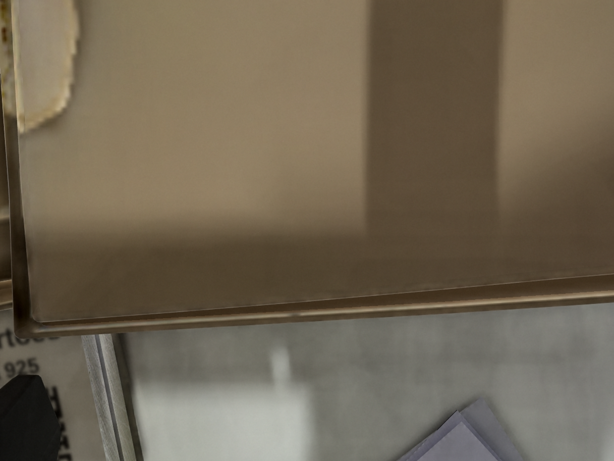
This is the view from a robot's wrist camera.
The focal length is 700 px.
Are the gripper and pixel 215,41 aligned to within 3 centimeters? no
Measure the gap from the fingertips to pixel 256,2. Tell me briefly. 5.7 centimeters.
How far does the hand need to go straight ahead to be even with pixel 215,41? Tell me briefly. Approx. 0.7 centimeters.
